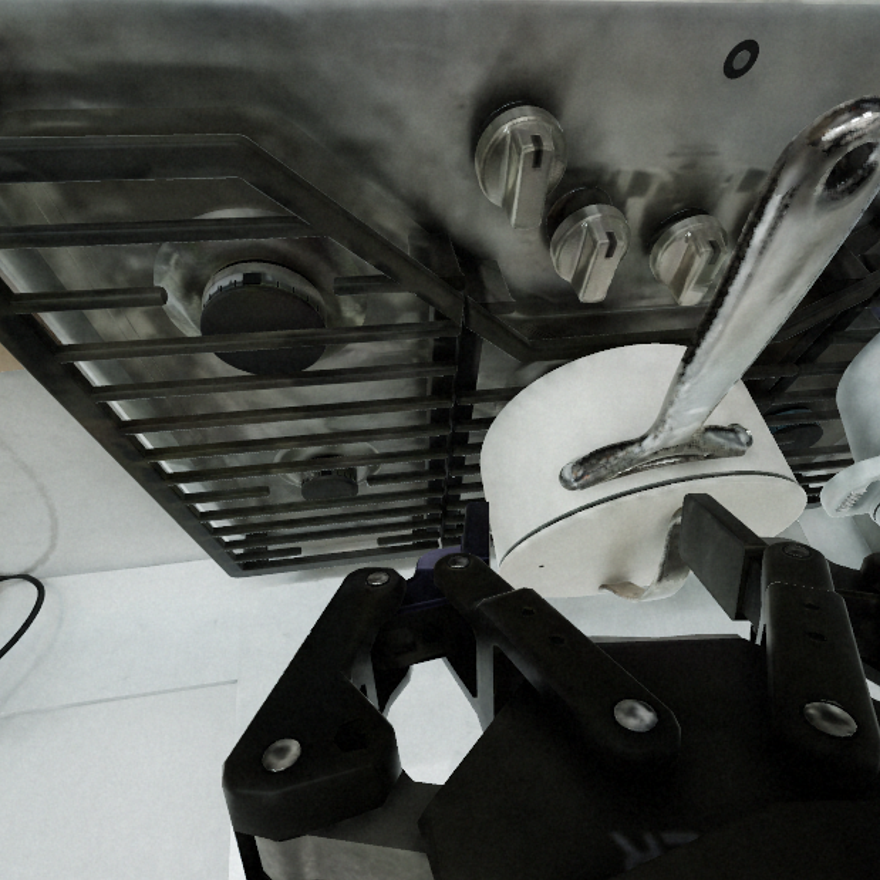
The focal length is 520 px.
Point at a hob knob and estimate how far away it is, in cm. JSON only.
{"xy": [688, 276], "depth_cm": 30.6}
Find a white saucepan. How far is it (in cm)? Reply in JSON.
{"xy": [623, 421], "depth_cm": 29.2}
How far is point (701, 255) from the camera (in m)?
0.292
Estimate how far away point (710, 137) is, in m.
0.272
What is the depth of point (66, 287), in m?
0.292
